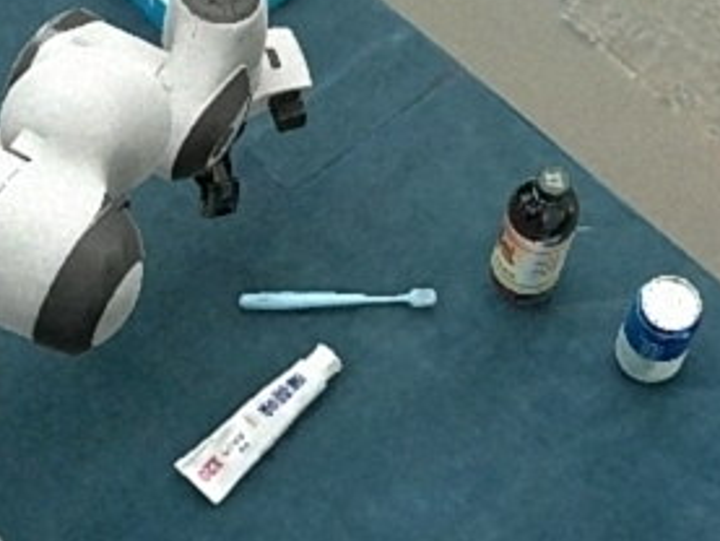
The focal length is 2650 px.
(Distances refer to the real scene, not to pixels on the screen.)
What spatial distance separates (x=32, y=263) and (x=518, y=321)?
0.858 meters

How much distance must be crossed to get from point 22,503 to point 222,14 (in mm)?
538

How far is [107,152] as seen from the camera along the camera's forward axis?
6.074 feet

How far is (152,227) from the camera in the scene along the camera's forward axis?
256.4cm

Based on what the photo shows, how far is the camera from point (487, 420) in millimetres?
2504

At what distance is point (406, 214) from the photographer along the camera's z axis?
259.4 centimetres

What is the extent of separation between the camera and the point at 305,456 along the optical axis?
2473mm

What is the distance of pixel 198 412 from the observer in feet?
8.146

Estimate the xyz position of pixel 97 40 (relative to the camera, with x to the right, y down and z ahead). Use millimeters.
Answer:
(-216, -189, 2173)

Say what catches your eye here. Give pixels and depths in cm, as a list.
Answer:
- dark brown bottle (544, 250): 245.4 cm
- white toothpaste tube (250, 425): 245.5 cm
- light blue toothbrush (326, 300): 253.4 cm

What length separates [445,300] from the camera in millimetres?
2556

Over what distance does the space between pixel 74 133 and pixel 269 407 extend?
669mm

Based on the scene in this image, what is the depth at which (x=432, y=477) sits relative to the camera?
2.474 meters

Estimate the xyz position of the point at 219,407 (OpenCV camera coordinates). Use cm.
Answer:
(-13.1, 12.8, 248.7)

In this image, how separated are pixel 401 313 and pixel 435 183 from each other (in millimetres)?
147
